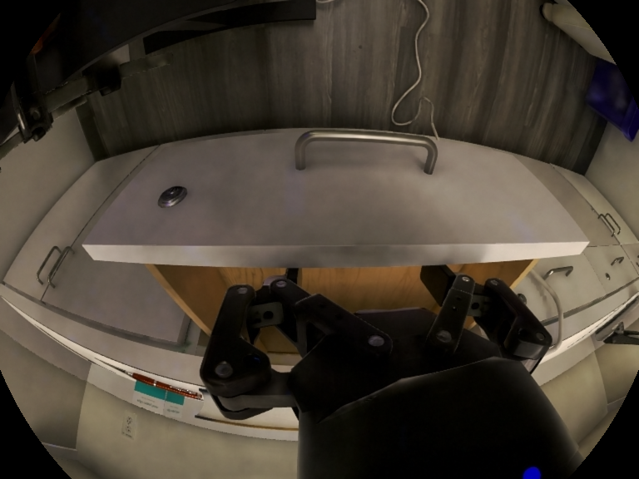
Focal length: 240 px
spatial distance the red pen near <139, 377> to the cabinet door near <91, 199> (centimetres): 61.6
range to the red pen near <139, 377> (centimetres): 25.6
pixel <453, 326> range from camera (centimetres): 7.5
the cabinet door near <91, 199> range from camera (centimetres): 50.5
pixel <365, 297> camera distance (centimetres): 36.2
